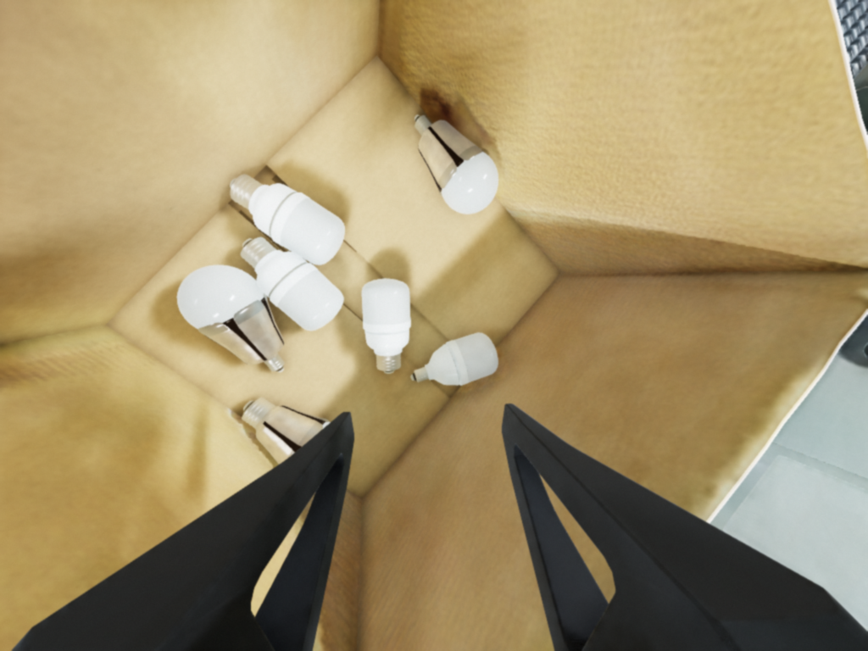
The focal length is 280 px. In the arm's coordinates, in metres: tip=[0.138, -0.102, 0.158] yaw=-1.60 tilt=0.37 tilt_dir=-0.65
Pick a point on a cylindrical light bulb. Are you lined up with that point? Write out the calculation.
Cylindrical light bulb: pixel (311, 224)
Where the gripper would land: (387, 339)
Error right in the image ≈ -0.061 m
Error up in the image ≈ 0.102 m
Image right, in the arm's axes = (cos(yaw), sin(yaw)) = (cos(-1.60), sin(-1.60)) = (-0.029, -1.000)
Image up, in the arm's axes = (-sin(yaw), cos(yaw)) = (1.000, -0.029)
Move = error right * image right + error up * image up = -0.061 * (-0.029, -1.000) + 0.102 * (1.000, -0.029) = (0.104, 0.058) m
Goal = tip + move = (0.138, -0.102) + (0.104, 0.058) = (0.242, -0.044) m
Length of the move = sqrt(0.104^2 + 0.058^2) = 0.119 m
Lined up (within 0.02 m)? 0.119 >= 0.02, so no
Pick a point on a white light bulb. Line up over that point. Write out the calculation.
White light bulb: pixel (381, 306)
Where the gripper would land: (387, 339)
Error right in the image ≈ -0.005 m
Error up in the image ≈ 0.032 m
Image right, in the arm's axes = (cos(yaw), sin(yaw)) = (cos(-1.60), sin(-1.60)) = (-0.029, -1.000)
Image up, in the arm's axes = (-sin(yaw), cos(yaw)) = (1.000, -0.029)
Move = error right * image right + error up * image up = -0.005 * (-0.029, -1.000) + 0.032 * (1.000, -0.029) = (0.032, 0.004) m
Goal = tip + move = (0.138, -0.102) + (0.032, 0.004) = (0.170, -0.098) m
Length of the move = sqrt(0.032^2 + 0.004^2) = 0.032 m
Lined up before moving (within 0.02 m)? 0.032 >= 0.02, so no
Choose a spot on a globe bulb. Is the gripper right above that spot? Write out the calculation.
Globe bulb: pixel (453, 168)
Where the gripper would land: (387, 339)
Error right in the image ≈ 0.064 m
Error up in the image ≈ 0.157 m
Image right, in the arm's axes = (cos(yaw), sin(yaw)) = (cos(-1.60), sin(-1.60)) = (-0.029, -1.000)
Image up, in the arm's axes = (-sin(yaw), cos(yaw)) = (1.000, -0.029)
Move = error right * image right + error up * image up = 0.064 * (-0.029, -1.000) + 0.157 * (1.000, -0.029) = (0.155, -0.069) m
Goal = tip + move = (0.138, -0.102) + (0.155, -0.069) = (0.293, -0.171) m
Length of the move = sqrt(0.155^2 + (-0.069)^2) = 0.170 m
Lined up (within 0.02 m)? 0.170 >= 0.02, so no
